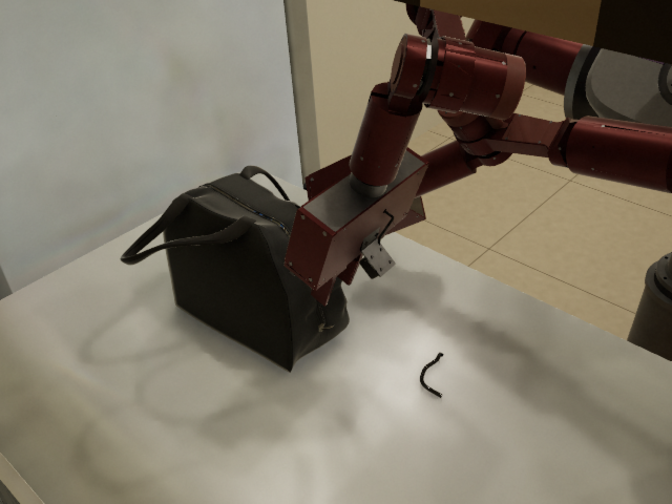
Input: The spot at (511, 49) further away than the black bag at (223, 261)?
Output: Yes.
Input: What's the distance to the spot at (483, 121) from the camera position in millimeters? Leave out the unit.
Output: 775
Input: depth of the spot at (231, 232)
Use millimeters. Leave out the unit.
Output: 808
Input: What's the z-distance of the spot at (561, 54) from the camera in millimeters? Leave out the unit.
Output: 1046
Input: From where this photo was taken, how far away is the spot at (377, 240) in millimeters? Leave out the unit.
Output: 737
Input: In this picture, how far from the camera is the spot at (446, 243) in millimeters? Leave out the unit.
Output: 2575
